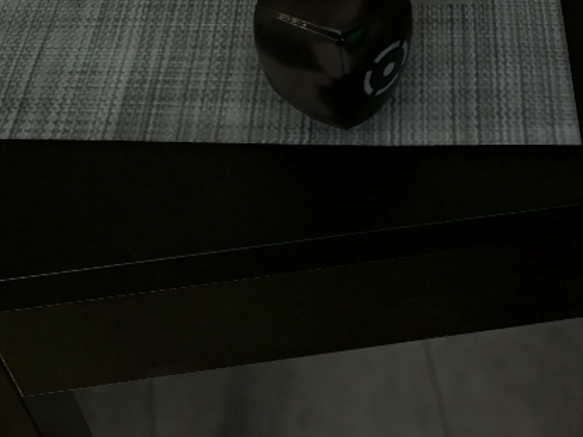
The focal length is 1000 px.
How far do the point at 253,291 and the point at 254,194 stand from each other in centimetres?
4.4

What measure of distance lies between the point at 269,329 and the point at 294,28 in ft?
0.40

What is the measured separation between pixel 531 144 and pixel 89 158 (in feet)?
0.50

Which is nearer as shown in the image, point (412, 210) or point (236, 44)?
point (412, 210)

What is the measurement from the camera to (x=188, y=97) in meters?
0.36

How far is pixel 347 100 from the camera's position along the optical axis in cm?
32.8

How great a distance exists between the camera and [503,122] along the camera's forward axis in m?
0.34

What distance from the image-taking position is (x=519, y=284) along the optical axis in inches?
14.91

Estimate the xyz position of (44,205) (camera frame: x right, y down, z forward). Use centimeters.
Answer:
(-8.2, -0.4, 33.6)

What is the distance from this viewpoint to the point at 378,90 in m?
0.33

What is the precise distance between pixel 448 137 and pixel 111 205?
116mm

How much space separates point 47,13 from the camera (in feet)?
1.30

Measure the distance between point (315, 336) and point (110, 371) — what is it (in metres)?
0.08

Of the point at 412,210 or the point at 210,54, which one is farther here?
the point at 210,54

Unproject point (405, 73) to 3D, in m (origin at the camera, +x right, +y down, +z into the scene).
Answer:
(0.042, -0.053, 0.361)

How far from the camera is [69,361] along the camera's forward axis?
0.38 metres

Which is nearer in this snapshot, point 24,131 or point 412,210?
point 412,210

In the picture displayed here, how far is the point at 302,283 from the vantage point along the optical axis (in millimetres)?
360

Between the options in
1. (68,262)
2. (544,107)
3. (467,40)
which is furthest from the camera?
(467,40)

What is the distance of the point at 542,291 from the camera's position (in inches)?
15.14

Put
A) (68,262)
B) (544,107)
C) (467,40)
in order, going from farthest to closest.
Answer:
(467,40) > (544,107) > (68,262)

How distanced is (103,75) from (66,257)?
0.08 meters

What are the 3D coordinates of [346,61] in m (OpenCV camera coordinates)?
(0.017, -0.050, 0.315)
